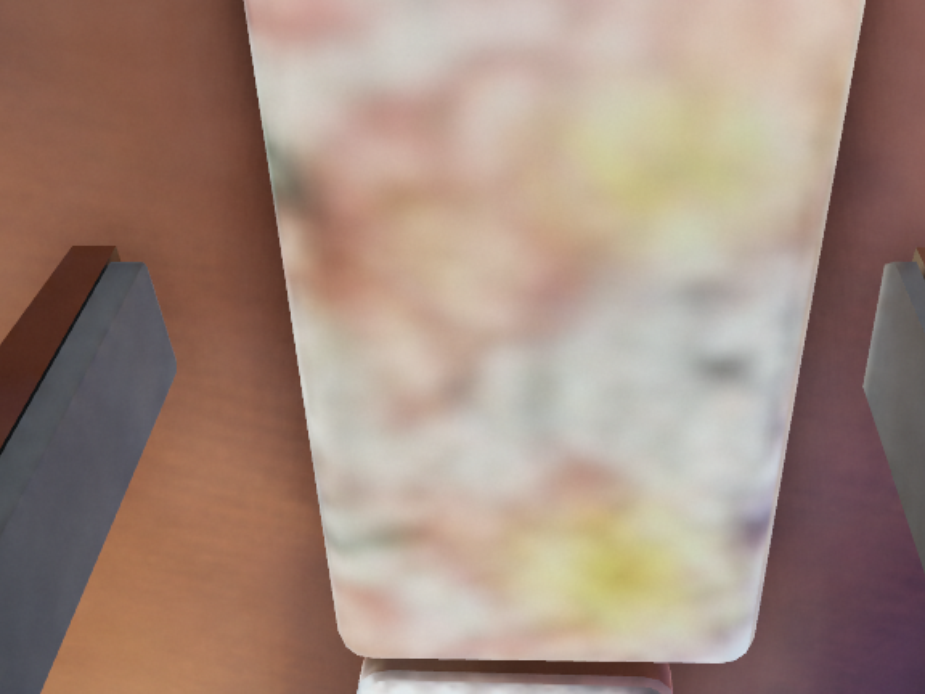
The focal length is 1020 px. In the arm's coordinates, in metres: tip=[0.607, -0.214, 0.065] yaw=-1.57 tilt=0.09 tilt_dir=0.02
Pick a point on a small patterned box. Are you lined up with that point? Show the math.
Small patterned box: pixel (556, 243)
Spot straight below the gripper: (519, 280)
Error right in the image ≈ 0.004 m
Error up in the image ≈ 0.005 m
Image right, in the arm's axes = (cos(yaw), sin(yaw)) = (cos(-1.57), sin(-1.57)) = (0.001, -1.000)
Image up, in the arm's axes = (-sin(yaw), cos(yaw)) = (1.000, 0.001)
Move = error right × image right + error up × image up = 0.004 × (0.001, -1.000) + 0.005 × (1.000, 0.001) = (0.005, -0.004) m
New position = tip + move = (0.607, -0.214) + (0.005, -0.004) = (0.612, -0.218) m
Length of the move = √(0.005² + (-0.004)²) = 0.006 m
Lined up (within 0.02 m)? 0.006 < 0.02, so yes
